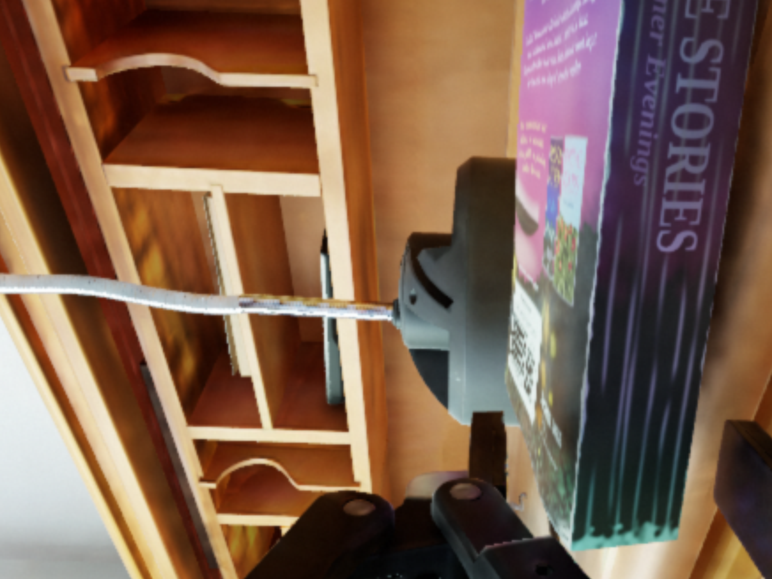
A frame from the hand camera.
Measured only along the gripper's pointing direction, how far away from the fingertips is the desk lamp at (475,314)?
Answer:
20.0 centimetres
Give the depth of the spot at pixel (464,278) relative to the camera.
Answer:
36.7 centimetres
what sideways move puts the gripper in line with the spot at pixel (540,307)?
Answer:
left by 1.4 centimetres
Verify: TCP axis passes within 2 centimetres of the spot at pixel (464,278). (Y/N)
Answer:
N
Horizontally speaking, is the desk lamp at (475,314) right of the tool tip? (Y/N)
Answer:
N
How far away along the pointing direction is the spot at pixel (436,303) from the gripper fingertips?
Answer:
21.4 centimetres
